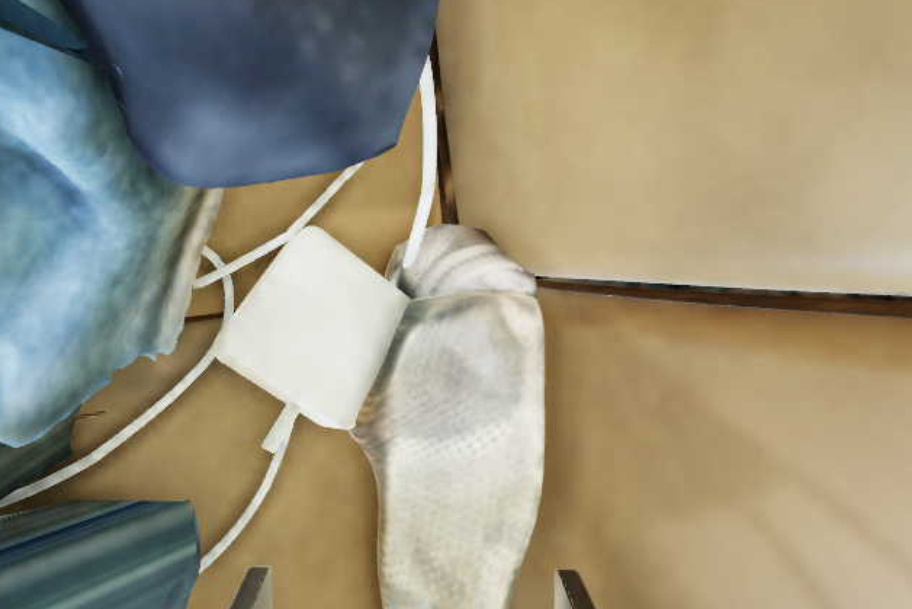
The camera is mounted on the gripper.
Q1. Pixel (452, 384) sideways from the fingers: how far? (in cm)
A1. Right by 1.8cm

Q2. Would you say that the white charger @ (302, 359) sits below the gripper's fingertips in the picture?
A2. No

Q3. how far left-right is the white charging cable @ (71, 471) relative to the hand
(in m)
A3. Left by 0.134m

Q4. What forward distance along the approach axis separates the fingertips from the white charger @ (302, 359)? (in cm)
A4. 5.3cm

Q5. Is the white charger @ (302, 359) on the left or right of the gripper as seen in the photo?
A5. Left

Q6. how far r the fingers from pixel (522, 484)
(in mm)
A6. 83mm

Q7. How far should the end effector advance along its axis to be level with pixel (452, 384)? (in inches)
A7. 1.9in

